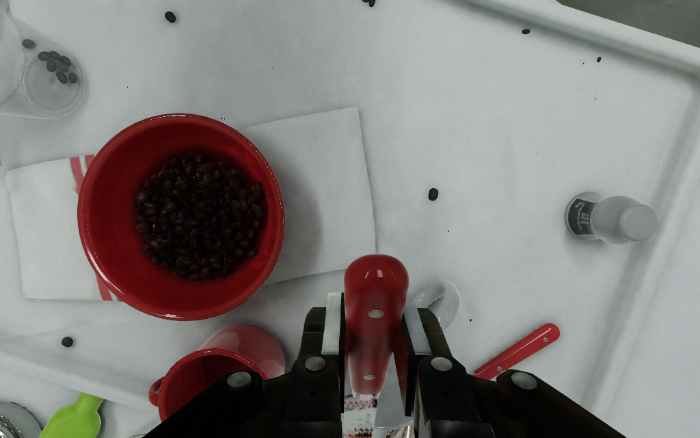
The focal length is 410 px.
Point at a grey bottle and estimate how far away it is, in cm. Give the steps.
Pixel: (592, 220)
Opposite edges: (564, 212), (657, 225)
Apparent span = sqrt((657 - 564)**2 + (225 - 212)**2) = 94 px
Physical span ~ 7.5 cm
Distance = focal length * physical span / apparent span = 410 * 7.5 / 94 = 32.7 cm
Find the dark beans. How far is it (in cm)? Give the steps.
Pixel: (203, 202)
Opposite edges: (197, 191), (202, 236)
Apparent span = sqrt((202 - 197)**2 + (236 - 191)**2) = 45 px
Physical span ~ 4.2 cm
Distance = focal length * physical span / apparent span = 410 * 4.2 / 45 = 38.3 cm
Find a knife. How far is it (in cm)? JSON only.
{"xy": [387, 287], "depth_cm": 10.4}
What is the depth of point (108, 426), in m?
0.409
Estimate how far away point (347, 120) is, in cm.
36.8
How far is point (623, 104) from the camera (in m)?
0.366
